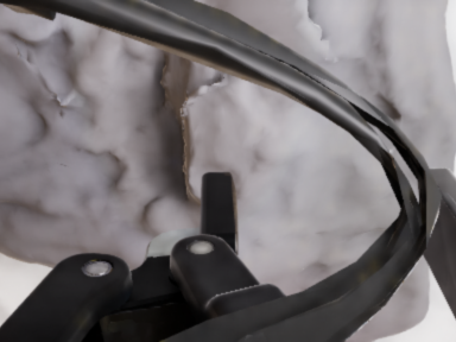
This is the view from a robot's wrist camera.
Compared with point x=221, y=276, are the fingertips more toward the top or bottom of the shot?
The fingertips are closer to the top edge than point x=221, y=276.
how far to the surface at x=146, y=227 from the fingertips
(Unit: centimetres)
13.6 centimetres in a straight line.
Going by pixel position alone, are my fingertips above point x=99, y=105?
No.
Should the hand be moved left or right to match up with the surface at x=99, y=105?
I'd say left.
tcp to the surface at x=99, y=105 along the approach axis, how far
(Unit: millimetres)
Close to 117 millimetres.
